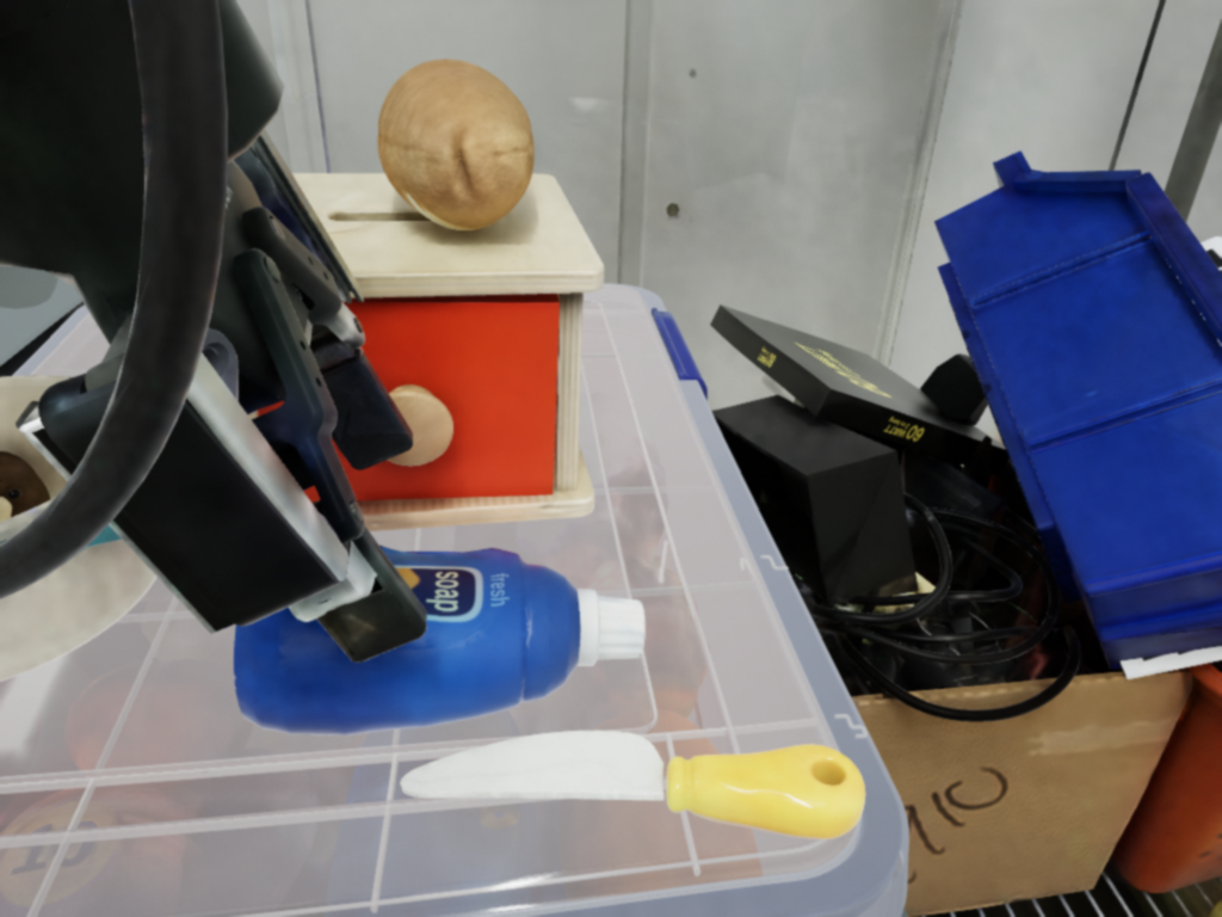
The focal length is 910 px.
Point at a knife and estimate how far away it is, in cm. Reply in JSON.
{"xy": [600, 762], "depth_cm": 26.7}
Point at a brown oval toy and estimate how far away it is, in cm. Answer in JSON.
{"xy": [481, 157], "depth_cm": 31.6}
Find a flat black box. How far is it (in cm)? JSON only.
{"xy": [856, 382], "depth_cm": 67.6}
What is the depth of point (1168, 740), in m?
0.545
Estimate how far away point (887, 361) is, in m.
1.533
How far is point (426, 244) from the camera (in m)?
0.350
